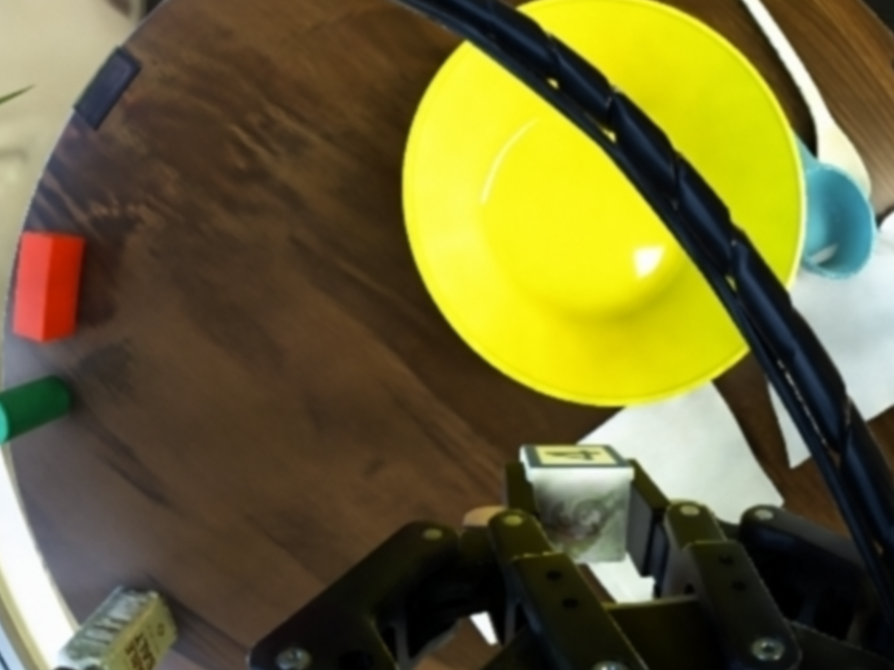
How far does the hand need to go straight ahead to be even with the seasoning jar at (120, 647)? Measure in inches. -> Something like 2.2 in.
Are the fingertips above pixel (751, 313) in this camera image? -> No.
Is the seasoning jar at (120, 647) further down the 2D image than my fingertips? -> Yes.
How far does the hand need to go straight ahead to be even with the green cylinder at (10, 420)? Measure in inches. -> Something like 2.5 in.
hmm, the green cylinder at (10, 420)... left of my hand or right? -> Easy: left.
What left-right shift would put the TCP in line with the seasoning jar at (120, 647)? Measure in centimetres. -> Just about 23.7 cm left.
